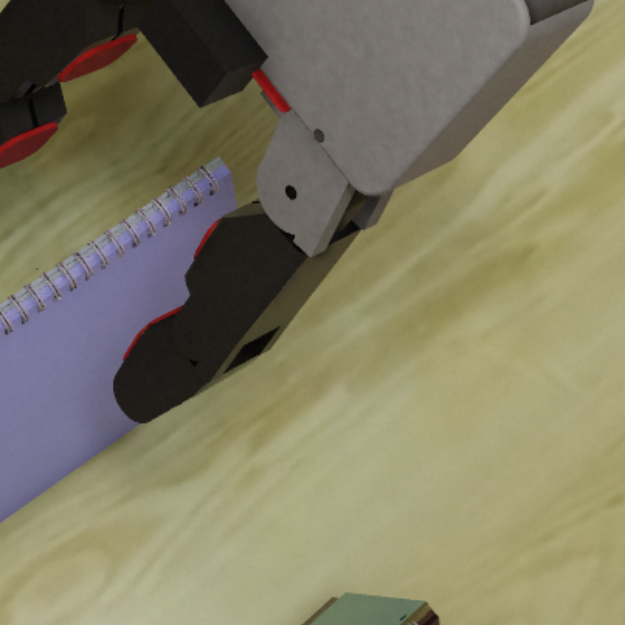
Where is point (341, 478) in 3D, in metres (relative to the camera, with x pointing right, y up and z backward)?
(0.015, -0.083, -1.155)

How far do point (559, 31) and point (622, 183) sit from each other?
42.9 centimetres

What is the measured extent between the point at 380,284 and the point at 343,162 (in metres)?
0.345

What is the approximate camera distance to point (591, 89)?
1.226m

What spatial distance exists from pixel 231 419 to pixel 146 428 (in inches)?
1.69

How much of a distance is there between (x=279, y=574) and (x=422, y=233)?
0.194 m

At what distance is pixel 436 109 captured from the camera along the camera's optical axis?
0.806 metres

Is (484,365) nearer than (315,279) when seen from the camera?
No

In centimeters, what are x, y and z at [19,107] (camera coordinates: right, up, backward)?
(-12.4, 8.7, -97.5)

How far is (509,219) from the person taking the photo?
3.941 feet

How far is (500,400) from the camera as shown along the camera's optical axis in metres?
1.173

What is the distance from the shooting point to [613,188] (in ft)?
3.974

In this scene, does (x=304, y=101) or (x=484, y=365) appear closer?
(x=304, y=101)

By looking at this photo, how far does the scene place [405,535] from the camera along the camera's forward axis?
45.27 inches

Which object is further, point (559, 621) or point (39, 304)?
point (559, 621)

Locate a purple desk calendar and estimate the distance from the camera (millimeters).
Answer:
(41, 345), 1028 millimeters

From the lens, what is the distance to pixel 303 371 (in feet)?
3.835

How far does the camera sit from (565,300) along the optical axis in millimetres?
1192
